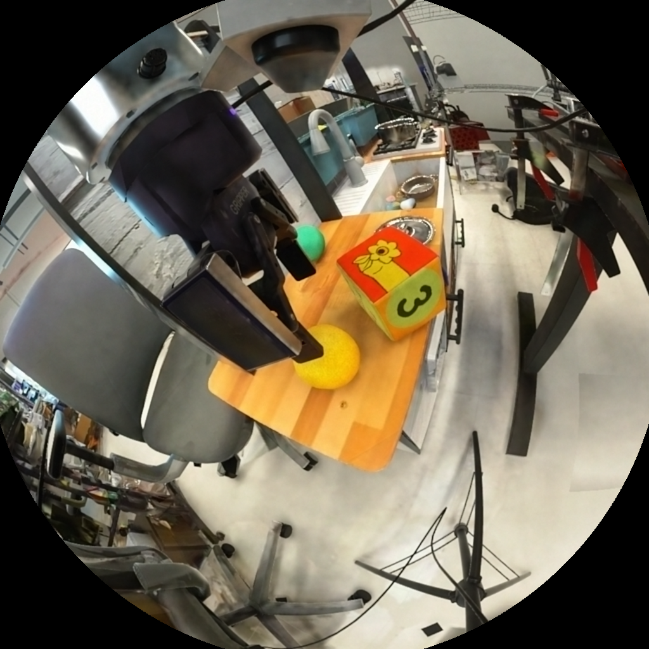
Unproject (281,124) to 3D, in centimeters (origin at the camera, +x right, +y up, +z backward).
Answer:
(-7.2, 33.4, -28.5)

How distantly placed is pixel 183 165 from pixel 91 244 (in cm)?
16.6

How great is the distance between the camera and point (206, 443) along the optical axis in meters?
0.39

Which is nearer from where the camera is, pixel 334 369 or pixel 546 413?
pixel 334 369

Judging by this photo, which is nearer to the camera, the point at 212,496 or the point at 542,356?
the point at 542,356

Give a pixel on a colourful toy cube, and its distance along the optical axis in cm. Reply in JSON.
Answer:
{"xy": [397, 272], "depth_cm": 18.8}

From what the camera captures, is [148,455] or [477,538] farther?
[148,455]

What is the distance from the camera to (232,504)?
742 millimetres

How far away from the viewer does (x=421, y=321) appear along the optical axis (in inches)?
8.81

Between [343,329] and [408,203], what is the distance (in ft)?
1.28

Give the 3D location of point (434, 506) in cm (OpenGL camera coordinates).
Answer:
(32.6, -53.9, -49.2)

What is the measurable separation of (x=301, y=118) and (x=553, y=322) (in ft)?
3.24

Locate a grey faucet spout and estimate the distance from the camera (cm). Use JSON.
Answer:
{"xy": [321, 147], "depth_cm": 36.6}

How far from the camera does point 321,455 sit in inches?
29.40

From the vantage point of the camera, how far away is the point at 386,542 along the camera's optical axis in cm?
47.7

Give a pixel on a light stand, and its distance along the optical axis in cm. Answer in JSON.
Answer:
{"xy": [477, 535], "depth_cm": 21.8}

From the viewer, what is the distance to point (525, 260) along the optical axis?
0.77 metres

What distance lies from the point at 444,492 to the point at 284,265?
2.432 feet

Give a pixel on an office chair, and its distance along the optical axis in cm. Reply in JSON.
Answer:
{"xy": [64, 350], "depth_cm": 37.5}

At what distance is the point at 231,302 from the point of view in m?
0.08

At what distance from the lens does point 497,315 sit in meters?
0.72
